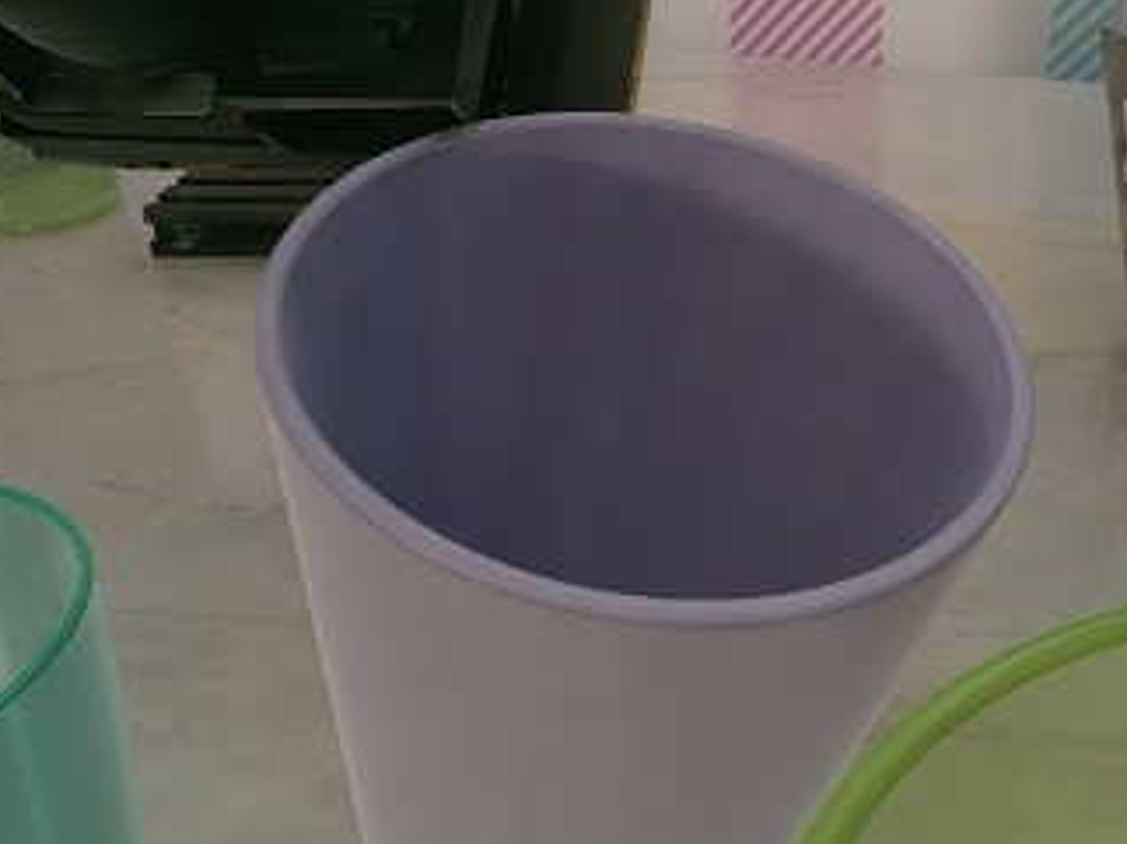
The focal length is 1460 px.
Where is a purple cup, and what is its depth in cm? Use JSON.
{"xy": [568, 705], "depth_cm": 14.5}
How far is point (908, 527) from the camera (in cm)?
19.3
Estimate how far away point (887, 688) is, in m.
0.17
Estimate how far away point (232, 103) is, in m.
0.19
